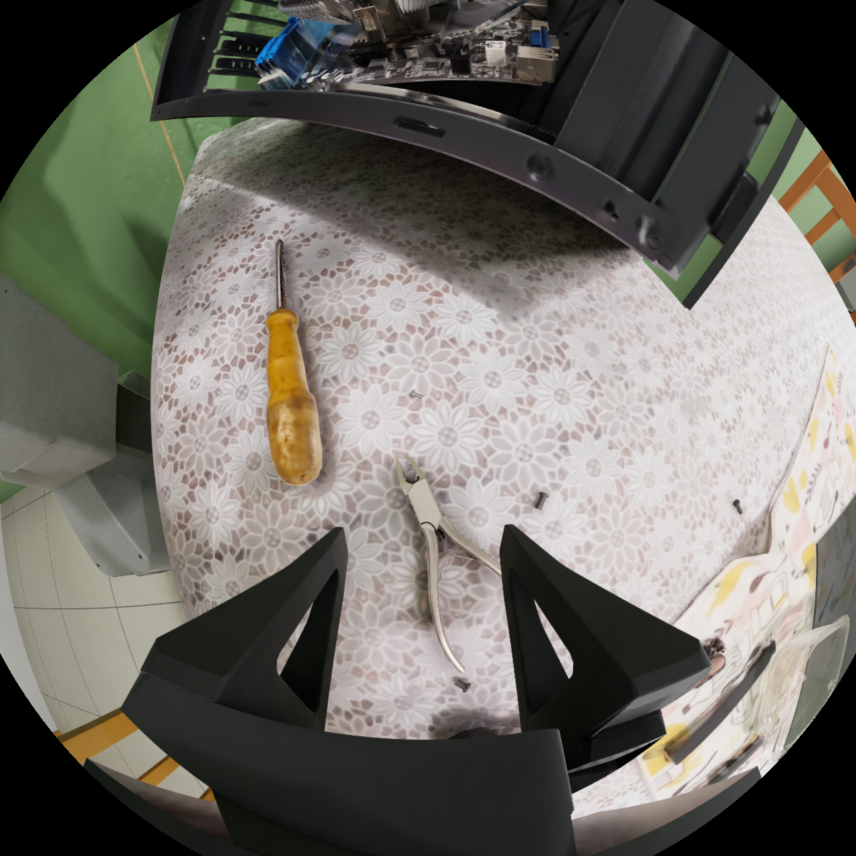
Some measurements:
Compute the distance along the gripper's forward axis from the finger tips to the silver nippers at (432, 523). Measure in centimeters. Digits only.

2.8

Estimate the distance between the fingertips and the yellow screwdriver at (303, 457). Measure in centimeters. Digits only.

6.1

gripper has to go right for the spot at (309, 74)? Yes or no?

No

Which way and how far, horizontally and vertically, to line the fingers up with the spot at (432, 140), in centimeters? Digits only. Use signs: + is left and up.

[-0.3, +13.1]

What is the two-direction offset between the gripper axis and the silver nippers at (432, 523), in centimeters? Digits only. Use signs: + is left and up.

[-0.4, -1.7]

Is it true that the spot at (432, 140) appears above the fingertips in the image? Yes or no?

Yes

